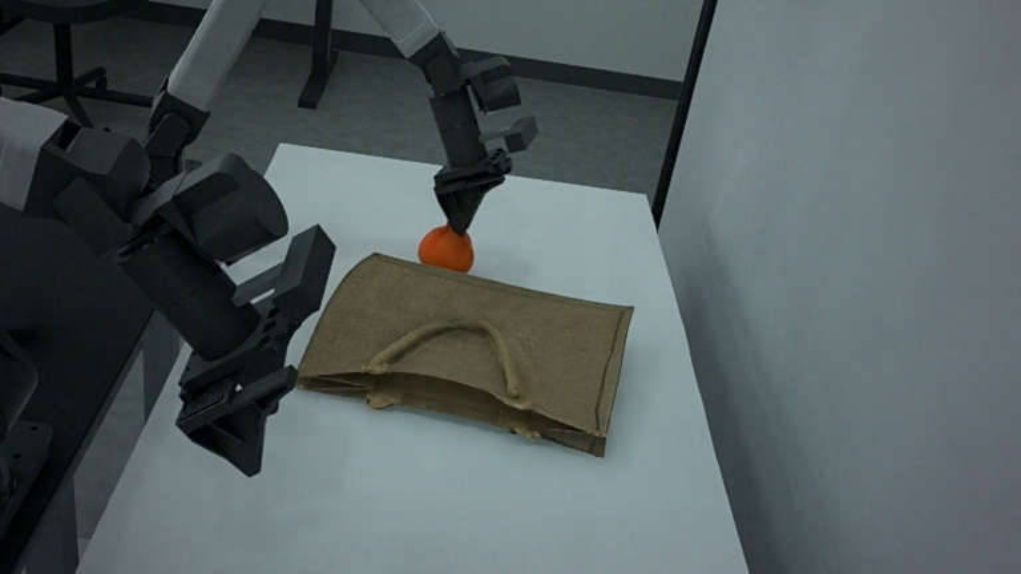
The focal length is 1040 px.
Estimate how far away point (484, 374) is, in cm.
124.9
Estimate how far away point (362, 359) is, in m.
1.25
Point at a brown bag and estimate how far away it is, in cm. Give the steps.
Location: (414, 314)
Edge pixels: (319, 319), (617, 382)
Size in pixels = √((617 - 319)² + (382 - 319)²) = 305 px
True size ≈ 38.4 cm
Depth = focal length · true size / size in pixels = 1040 · 38.4 / 305 = 130.9 cm
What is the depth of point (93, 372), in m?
1.10
